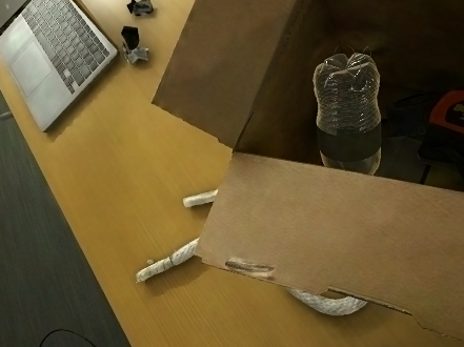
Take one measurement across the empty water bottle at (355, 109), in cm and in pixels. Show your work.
True span ~ 5.8 cm
Opposite edges: (317, 111), (378, 109)
Span in pixels = sqrt((378 - 317)**2 + (111 - 109)**2) = 61 px
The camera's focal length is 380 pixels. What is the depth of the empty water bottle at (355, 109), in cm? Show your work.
Depth = focal length * true span / span in pixels = 380 * 5.8 / 61 = 36.1 cm
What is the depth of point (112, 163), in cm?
65.3
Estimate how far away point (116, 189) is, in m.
0.64
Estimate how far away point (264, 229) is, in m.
0.26
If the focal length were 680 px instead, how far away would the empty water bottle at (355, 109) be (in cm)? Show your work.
Depth = focal length * true span / span in pixels = 680 * 5.8 / 61 = 64.7 cm
